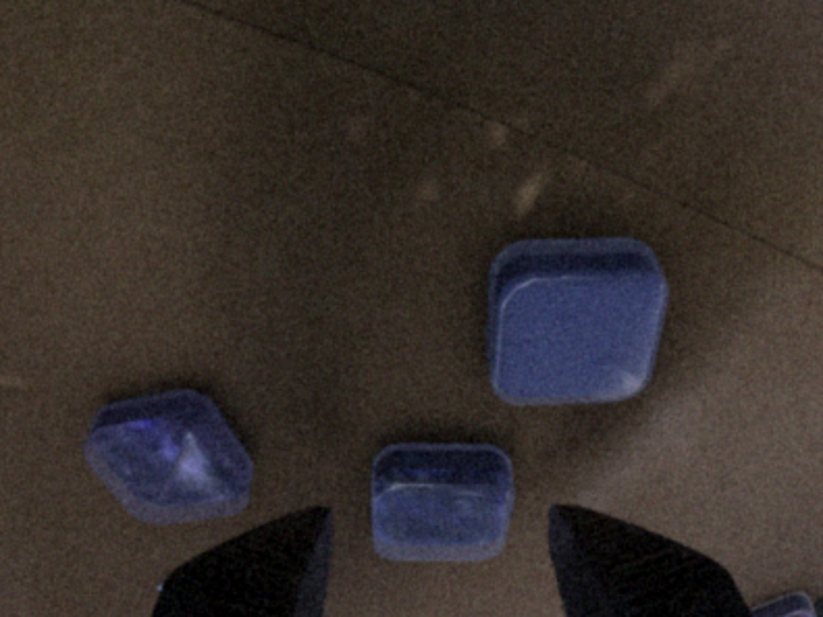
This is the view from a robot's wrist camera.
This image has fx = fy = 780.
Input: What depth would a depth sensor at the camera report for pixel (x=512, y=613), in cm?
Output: 24.5 cm from the camera.
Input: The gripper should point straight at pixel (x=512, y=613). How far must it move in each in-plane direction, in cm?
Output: I'd say 2.8 cm right and 7.1 cm down.
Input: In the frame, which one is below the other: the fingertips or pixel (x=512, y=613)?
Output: In the frame, pixel (x=512, y=613) is below the fingertips.
